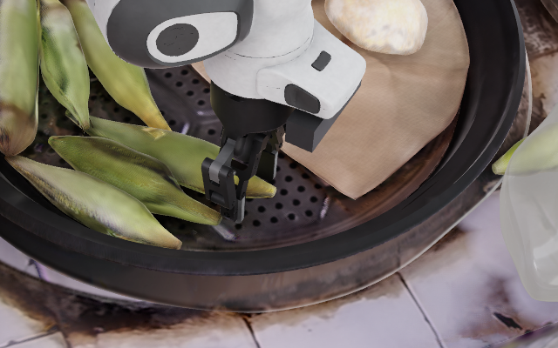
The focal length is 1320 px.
Prompt: Need depth of the small green corn cob near (87,154) from the camera. (in metres)
Response: 1.22

Prompt: Distance from camera: which is greater, the point at (91,54) or the point at (245,344)?
Response: point at (91,54)

Prompt: If I'm looking through this camera, how far away is the point at (77,291)? (in metres)
Response: 1.17

Prompt: I want to know how far the point at (274,210) is from the camera. (in metres)
Response: 1.24

